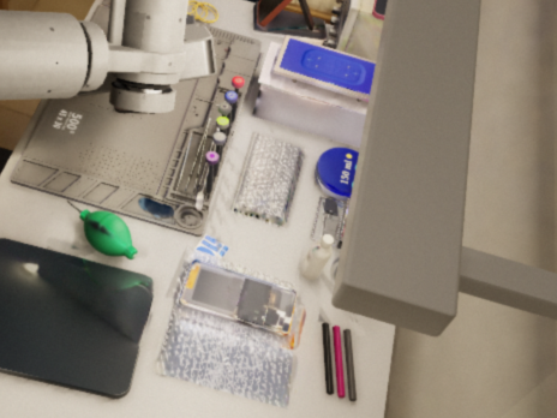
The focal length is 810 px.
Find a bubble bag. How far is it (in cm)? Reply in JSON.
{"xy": [251, 375], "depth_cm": 110.0}
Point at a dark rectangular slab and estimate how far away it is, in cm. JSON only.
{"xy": [90, 327], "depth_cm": 109.5}
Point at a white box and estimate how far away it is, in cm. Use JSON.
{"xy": [288, 101], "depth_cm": 132.2}
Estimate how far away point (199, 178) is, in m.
1.27
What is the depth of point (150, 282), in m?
1.15
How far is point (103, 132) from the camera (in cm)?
130.5
